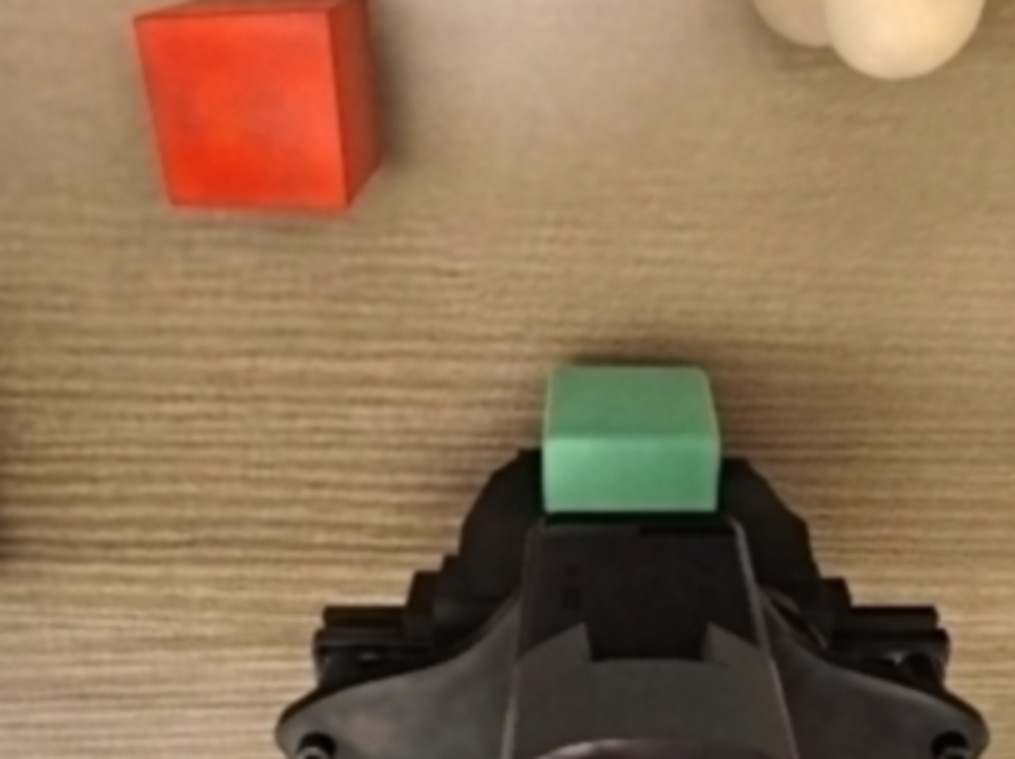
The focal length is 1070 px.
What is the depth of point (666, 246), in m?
0.20
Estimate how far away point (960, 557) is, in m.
0.23
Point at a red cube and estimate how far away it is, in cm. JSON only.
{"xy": [246, 65], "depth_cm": 15.8}
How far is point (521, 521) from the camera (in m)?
0.18
